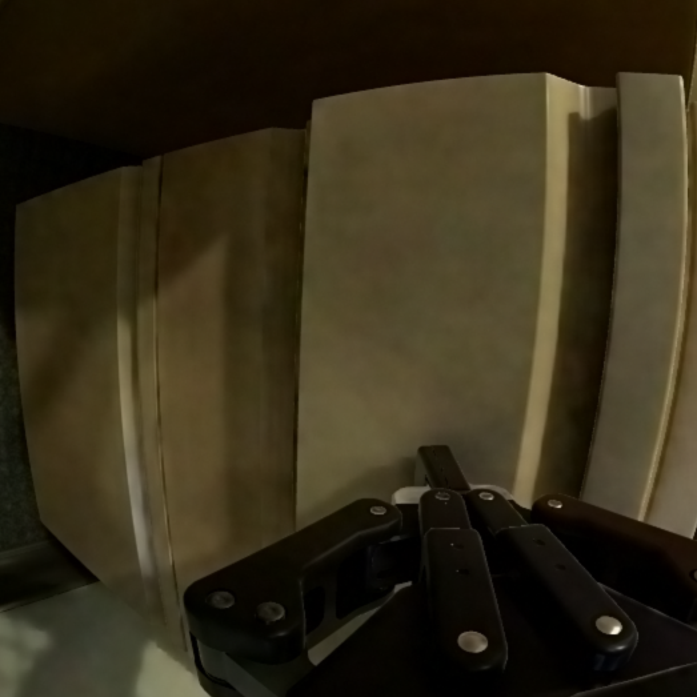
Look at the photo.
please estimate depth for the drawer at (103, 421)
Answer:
14.0in.
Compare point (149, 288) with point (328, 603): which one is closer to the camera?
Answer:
Point (328, 603).
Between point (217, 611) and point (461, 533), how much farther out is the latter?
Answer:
0.8in.
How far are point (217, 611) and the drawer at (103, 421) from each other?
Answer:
13.0in.
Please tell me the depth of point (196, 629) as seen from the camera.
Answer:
3.0in.
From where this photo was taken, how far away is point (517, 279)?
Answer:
5.8in.
